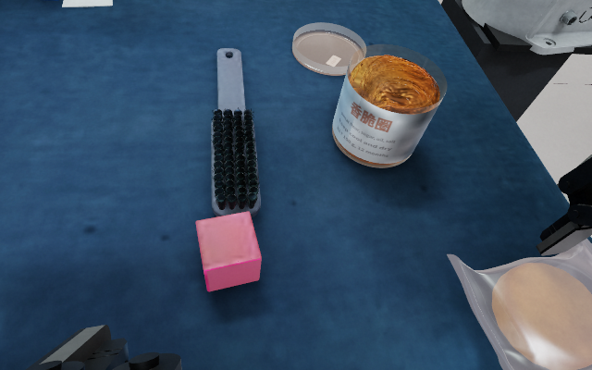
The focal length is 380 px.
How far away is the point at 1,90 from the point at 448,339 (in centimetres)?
42.3

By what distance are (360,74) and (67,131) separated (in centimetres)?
25.3

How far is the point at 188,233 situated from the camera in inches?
10.93

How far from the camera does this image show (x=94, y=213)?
278 mm

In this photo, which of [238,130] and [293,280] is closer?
[293,280]

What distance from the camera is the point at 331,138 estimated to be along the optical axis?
0.354m

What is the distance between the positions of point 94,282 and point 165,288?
0.046m

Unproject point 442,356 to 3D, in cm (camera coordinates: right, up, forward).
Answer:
(9.6, -11.3, 24.7)

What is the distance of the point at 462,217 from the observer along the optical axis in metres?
0.317

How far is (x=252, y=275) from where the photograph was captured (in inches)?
9.89

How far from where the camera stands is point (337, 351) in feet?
0.791

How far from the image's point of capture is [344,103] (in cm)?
31.0

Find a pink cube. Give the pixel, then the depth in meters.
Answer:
(224,269), 0.231 meters

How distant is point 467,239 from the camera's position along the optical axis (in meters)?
0.305

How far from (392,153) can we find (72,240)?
0.253 m

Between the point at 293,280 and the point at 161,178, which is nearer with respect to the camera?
the point at 293,280

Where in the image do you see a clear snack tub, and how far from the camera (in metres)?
[386,104], 0.278 metres

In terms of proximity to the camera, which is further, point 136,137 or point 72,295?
point 136,137

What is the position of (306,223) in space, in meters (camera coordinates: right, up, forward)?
(0.008, -0.030, 0.295)
